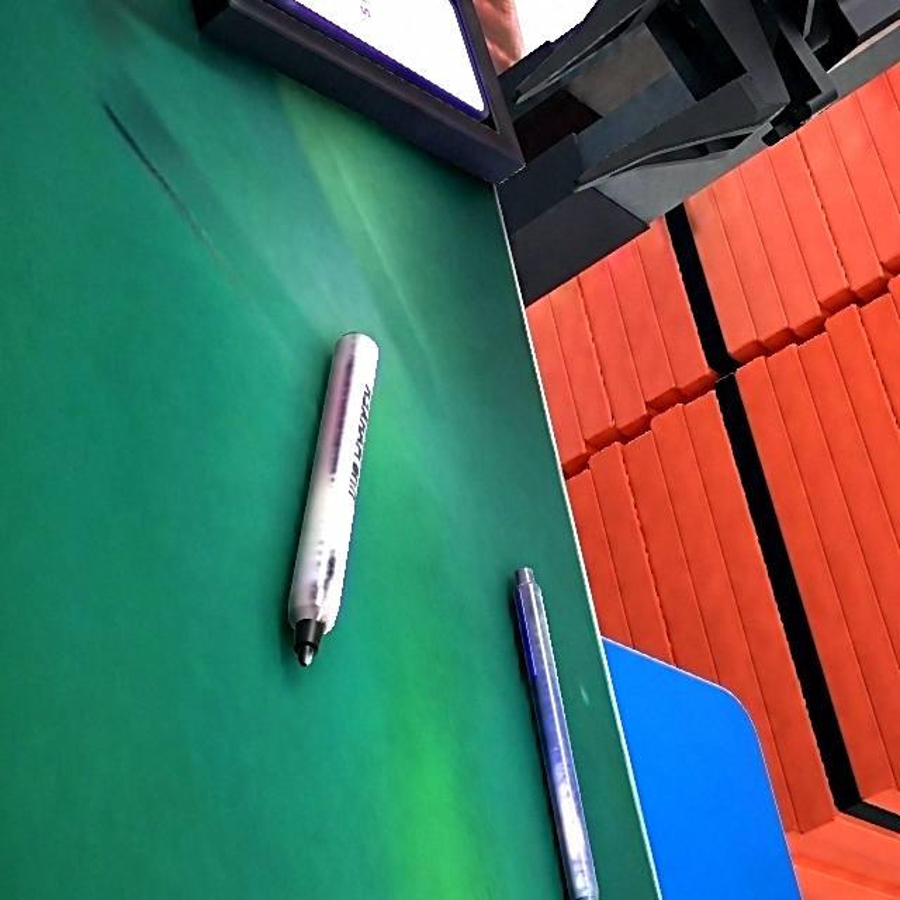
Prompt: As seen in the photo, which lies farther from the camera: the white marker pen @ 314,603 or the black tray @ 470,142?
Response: the black tray

